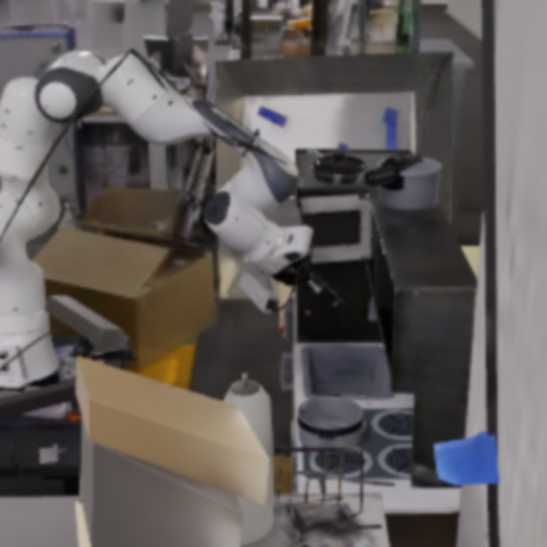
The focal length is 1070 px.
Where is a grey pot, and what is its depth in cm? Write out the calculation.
Location: (328, 421)
Edge pixels: (297, 421), (362, 421)
Size in the image = 362 − 297 = 65 px
Actual size ≈ 11.9 cm
Distance = focal length × actual size / size in the image = 1070 × 11.9 / 65 = 195.9 cm
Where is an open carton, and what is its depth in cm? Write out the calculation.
Location: (145, 419)
Edge pixels: (158, 467), (186, 390)
Size in the image = √((186 − 158)² + (467 − 390)²) = 82 px
Actual size ≈ 8.5 cm
Distance = focal length × actual size / size in the image = 1070 × 8.5 / 82 = 110.9 cm
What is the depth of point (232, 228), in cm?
199.0
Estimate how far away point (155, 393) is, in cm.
111.9
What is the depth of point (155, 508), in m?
1.082
